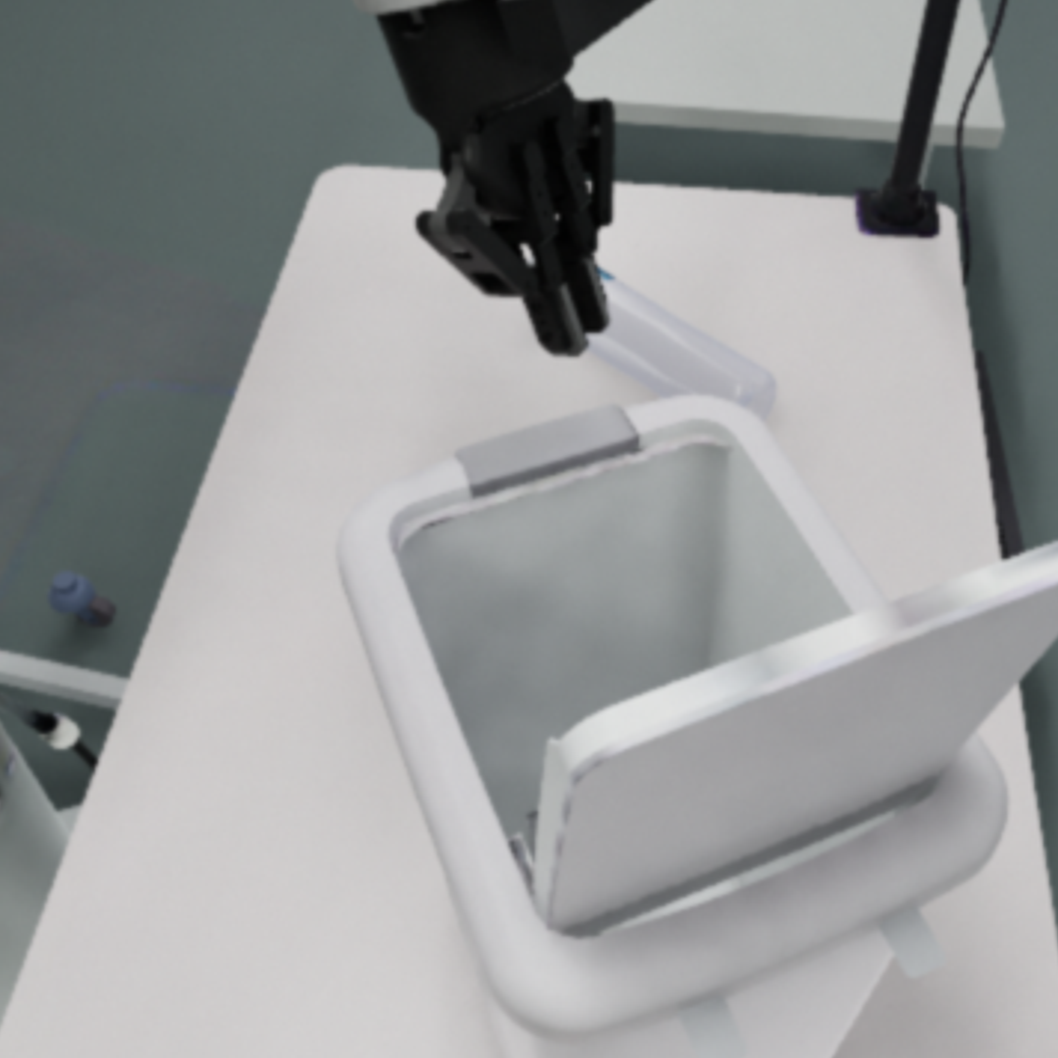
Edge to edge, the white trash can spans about 21.5 centimetres.
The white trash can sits 32.6 centimetres from the camera.
